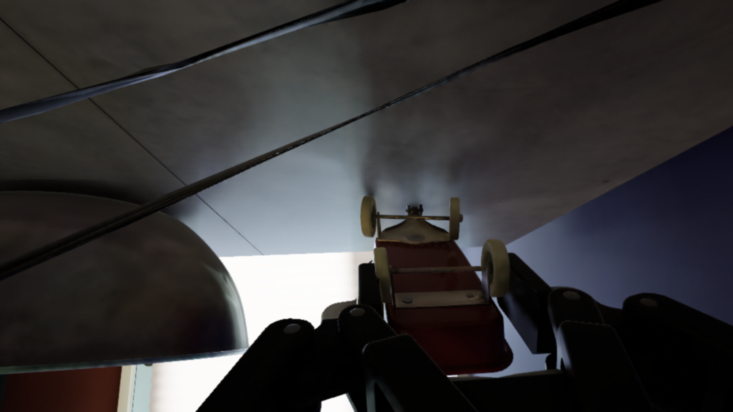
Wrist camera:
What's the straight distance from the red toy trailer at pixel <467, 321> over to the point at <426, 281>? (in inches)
1.3
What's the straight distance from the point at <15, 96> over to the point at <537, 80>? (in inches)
5.9
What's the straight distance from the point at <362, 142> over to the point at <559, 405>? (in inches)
4.2
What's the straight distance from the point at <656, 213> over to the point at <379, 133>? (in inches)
7.1
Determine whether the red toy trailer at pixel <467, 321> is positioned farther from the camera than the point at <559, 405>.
Yep.
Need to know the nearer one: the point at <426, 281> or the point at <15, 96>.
point at <15, 96>
